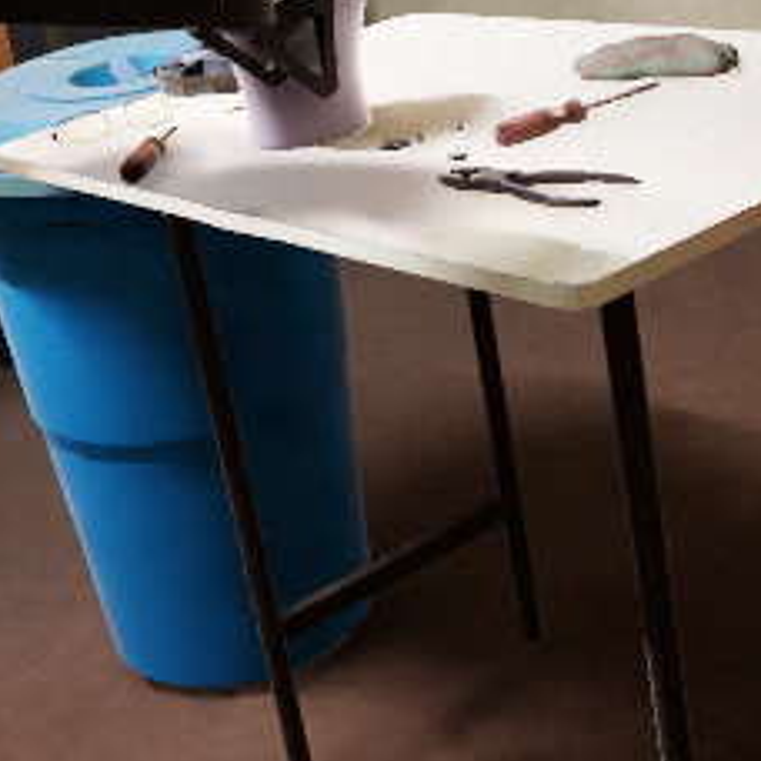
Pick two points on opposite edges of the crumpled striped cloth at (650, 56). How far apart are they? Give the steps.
Physical size ≈ 15.8 cm
Edges: (574, 62), (736, 51)
Size in the image = sqrt((736 - 574)^2 + (62 - 51)^2) = 162 px
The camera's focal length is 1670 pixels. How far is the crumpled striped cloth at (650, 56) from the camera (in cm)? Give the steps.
Distance = focal length * physical size / size in the image = 1670 * 15.8 / 162 = 162.9 cm
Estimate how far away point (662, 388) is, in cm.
294.9
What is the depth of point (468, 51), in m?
1.847
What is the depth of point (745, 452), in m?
2.666
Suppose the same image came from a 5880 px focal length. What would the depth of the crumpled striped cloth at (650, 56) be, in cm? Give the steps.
Distance = focal length * physical size / size in the image = 5880 * 15.8 / 162 = 573.5 cm
